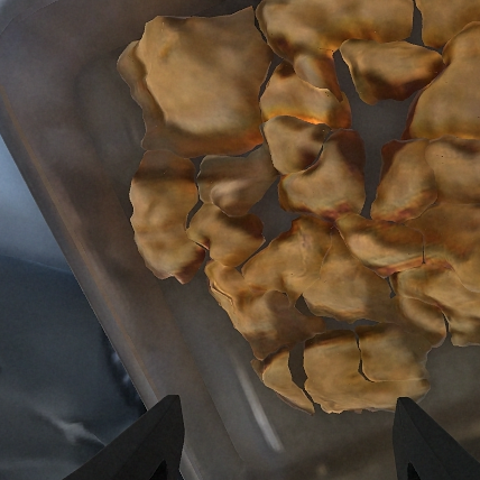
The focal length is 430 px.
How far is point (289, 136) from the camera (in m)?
0.160
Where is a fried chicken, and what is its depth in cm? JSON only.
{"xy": [192, 68], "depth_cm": 15.1}
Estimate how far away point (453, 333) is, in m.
0.197
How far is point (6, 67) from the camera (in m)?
0.150
